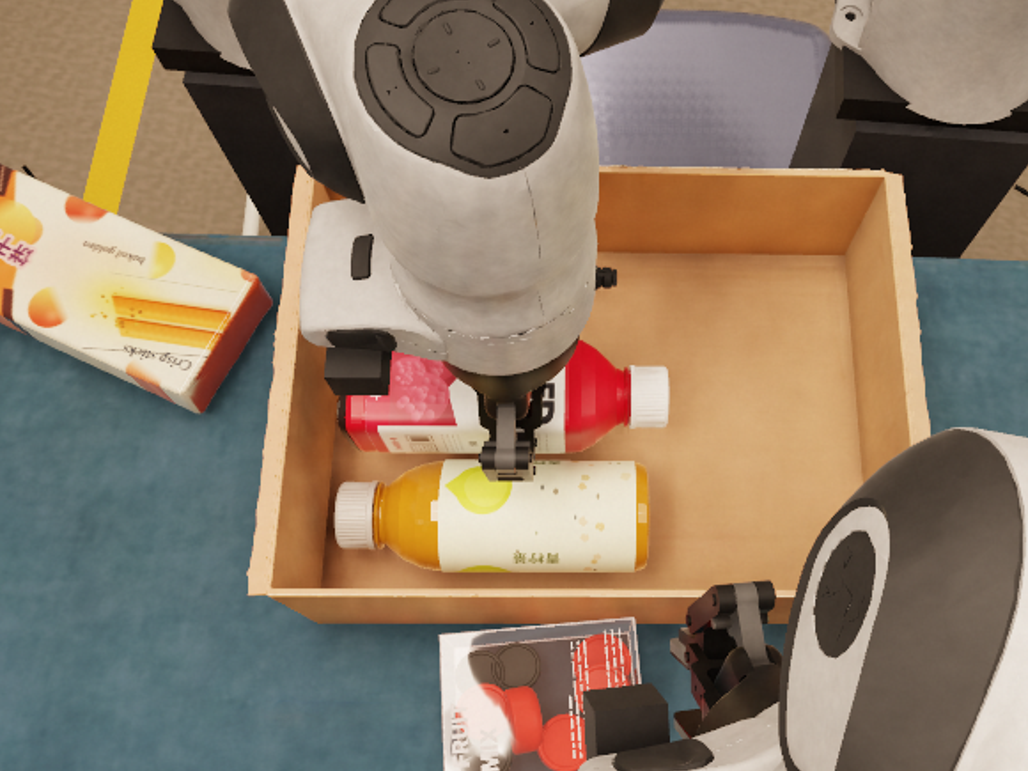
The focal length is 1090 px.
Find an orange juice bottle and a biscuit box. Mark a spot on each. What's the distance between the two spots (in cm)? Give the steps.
Orange juice bottle: at (566, 525), depth ~ 63.0 cm
Biscuit box: at (15, 252), depth ~ 70.8 cm
Gap across the image ~ 39.8 cm
Depth gap = 70.8 - 63.0 = 7.8 cm
Total distance = sqrt(gap across the image**2 + depth gap**2) = sqrt(39.8**2 + 7.8**2) = 40.6 cm
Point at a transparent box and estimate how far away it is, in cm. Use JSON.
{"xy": [498, 732], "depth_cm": 58.9}
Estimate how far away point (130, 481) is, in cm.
70.1
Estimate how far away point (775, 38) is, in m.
1.386
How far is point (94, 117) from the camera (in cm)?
161.2
